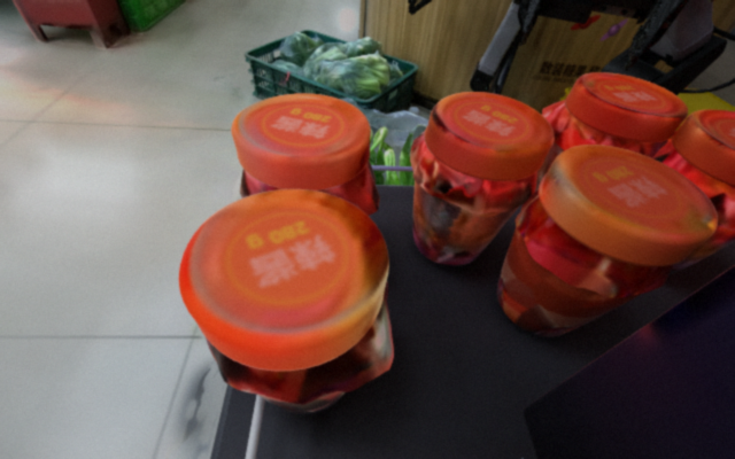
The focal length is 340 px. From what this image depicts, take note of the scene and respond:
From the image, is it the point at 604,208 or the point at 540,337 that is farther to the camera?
the point at 540,337

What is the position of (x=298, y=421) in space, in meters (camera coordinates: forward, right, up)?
(0.222, -0.045, -0.126)

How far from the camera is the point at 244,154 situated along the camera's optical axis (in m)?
0.197

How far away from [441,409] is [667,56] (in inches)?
23.51

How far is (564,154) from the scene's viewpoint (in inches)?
8.35

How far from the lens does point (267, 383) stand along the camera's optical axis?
14.4 centimetres

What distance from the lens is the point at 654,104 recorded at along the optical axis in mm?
270

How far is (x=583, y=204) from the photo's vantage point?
0.598 feet

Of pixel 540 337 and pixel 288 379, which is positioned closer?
pixel 288 379

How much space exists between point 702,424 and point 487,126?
0.594 feet

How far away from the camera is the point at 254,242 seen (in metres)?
0.149

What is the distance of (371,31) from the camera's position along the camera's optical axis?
157.5cm

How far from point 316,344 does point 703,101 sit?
144.1 centimetres

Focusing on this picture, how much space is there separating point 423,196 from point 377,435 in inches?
6.65

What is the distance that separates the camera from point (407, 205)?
0.367m

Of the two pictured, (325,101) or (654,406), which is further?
(325,101)

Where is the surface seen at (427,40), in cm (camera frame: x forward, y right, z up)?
(130.1, 23.1, 72.4)
